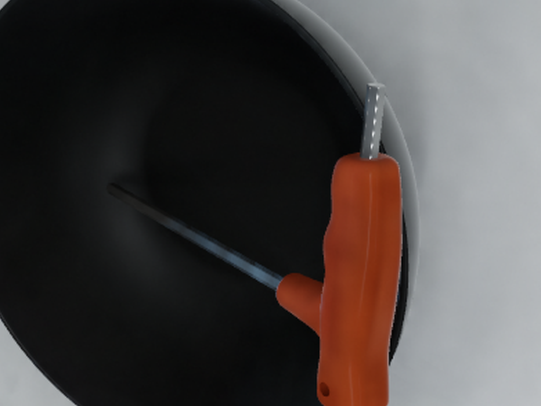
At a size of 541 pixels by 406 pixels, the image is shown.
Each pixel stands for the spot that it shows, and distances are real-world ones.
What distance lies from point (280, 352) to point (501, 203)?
3.89 inches

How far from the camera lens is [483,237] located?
0.29 metres

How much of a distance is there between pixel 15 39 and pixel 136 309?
118 millimetres

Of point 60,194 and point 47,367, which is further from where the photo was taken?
point 60,194

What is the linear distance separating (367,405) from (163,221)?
0.11 meters

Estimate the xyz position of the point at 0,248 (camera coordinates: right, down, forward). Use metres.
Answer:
(-0.102, 0.017, 0.313)

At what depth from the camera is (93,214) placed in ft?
1.11

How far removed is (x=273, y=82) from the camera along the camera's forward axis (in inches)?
11.85

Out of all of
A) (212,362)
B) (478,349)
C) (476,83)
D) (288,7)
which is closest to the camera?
(288,7)

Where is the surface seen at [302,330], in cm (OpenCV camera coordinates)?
(1.2, 4.8, 31.5)

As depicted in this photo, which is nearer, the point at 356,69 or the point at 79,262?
the point at 356,69

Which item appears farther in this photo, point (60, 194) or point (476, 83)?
point (60, 194)

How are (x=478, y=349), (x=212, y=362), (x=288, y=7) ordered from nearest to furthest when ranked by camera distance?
(x=288, y=7)
(x=478, y=349)
(x=212, y=362)

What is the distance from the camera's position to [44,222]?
0.33 metres

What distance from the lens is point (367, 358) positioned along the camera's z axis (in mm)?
225

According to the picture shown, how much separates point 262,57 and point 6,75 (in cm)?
8.9

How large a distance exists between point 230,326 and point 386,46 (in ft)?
0.41

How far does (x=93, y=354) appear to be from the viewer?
32.0 cm

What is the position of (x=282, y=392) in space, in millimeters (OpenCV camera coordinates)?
(4, 68, 298)

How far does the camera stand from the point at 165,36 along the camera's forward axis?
0.30 meters

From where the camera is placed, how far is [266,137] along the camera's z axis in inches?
12.17

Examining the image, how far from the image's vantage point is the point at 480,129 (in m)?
0.28

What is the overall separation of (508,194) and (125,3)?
14.4 cm
